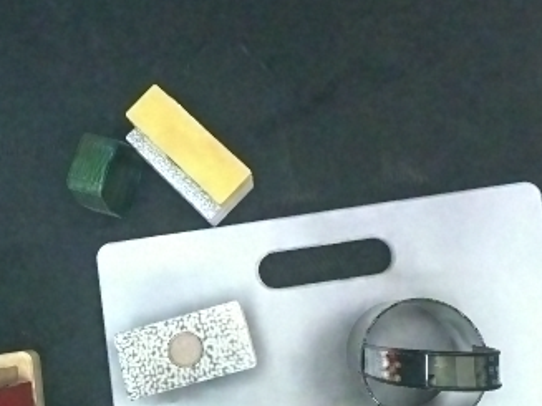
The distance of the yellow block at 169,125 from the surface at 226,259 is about 82 millimeters.
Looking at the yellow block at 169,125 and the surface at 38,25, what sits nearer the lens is the yellow block at 169,125.
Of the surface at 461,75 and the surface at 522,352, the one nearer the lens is the surface at 522,352.
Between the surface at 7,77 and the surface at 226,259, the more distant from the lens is the surface at 7,77.
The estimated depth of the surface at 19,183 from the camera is 239 millimeters.
